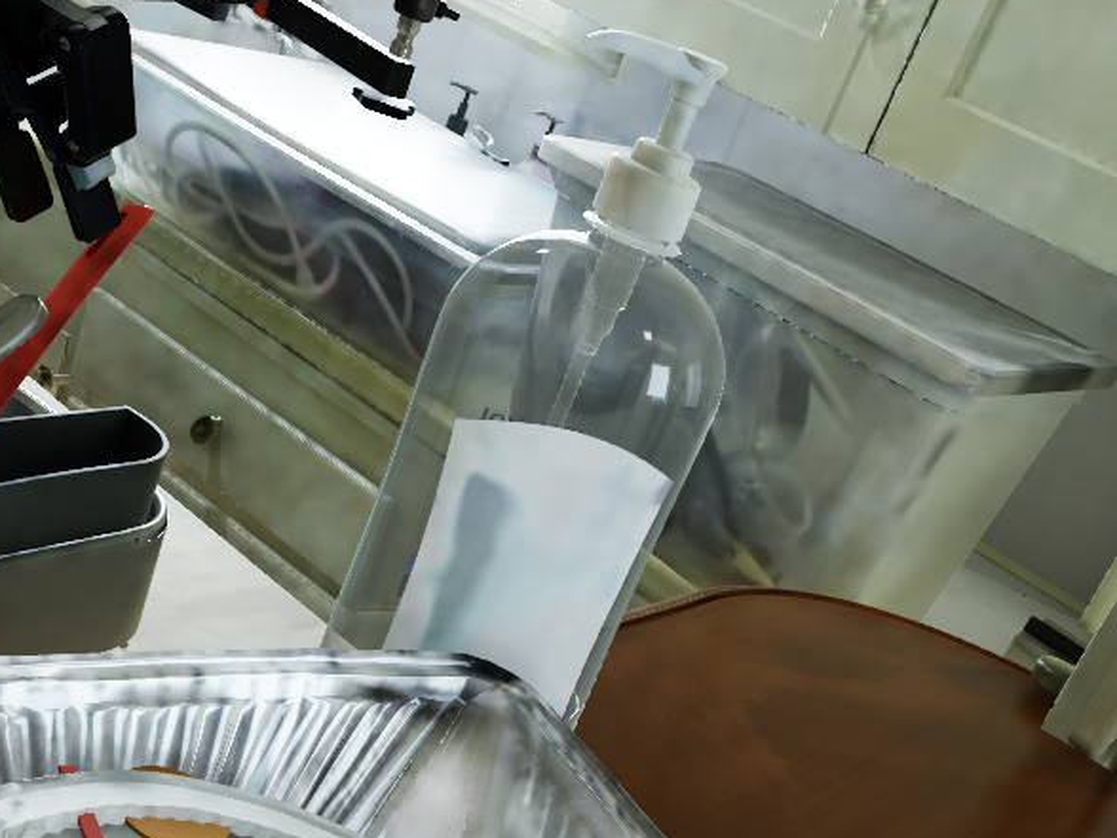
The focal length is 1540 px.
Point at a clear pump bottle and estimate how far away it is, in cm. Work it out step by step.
Position in the image: (614, 352)
Endpoints: (406, 410), (672, 507)
Span in the image = √((672 - 406)² + (507 - 410)²) = 283 px
True span ≈ 9.6 cm
Depth = focal length × true span / span in the image = 1540 × 9.6 / 283 = 52.2 cm
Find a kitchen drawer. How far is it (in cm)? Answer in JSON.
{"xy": [285, 493], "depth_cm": 148.4}
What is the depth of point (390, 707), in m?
0.483
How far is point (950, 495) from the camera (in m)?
1.183
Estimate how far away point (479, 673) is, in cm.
50.2
